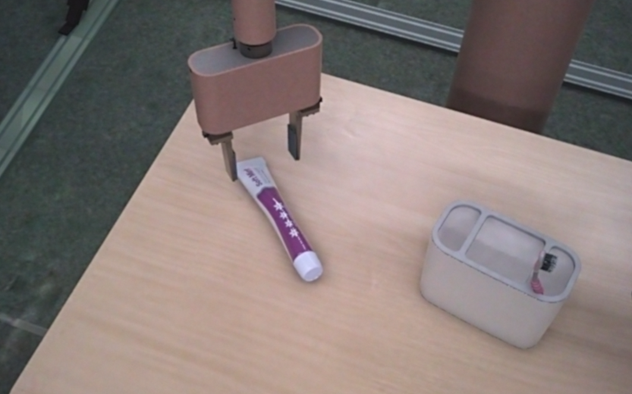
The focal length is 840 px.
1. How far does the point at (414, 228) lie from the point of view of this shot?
Roughly 103.6 centimetres.
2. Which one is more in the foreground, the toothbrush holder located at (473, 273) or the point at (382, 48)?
The toothbrush holder located at (473, 273).
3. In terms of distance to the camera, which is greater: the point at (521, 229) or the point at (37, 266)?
The point at (37, 266).
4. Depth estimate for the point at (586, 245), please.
Roughly 103.5 centimetres.
